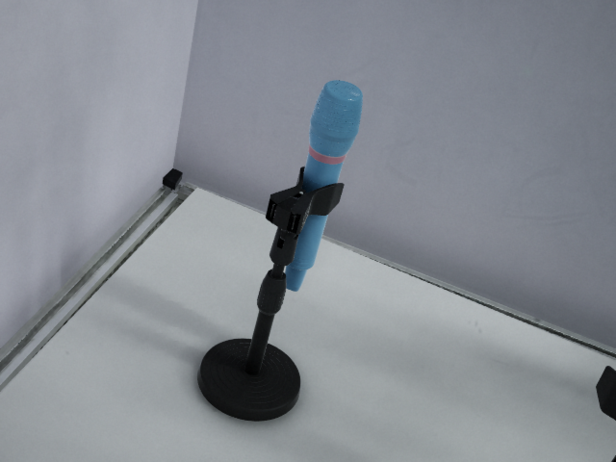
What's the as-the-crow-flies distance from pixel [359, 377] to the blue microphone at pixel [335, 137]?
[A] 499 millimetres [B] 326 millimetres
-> B
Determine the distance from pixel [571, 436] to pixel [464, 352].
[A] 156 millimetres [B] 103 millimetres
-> A
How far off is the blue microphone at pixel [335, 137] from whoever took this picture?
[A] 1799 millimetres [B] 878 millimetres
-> B
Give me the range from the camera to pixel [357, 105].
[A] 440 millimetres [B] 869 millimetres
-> B
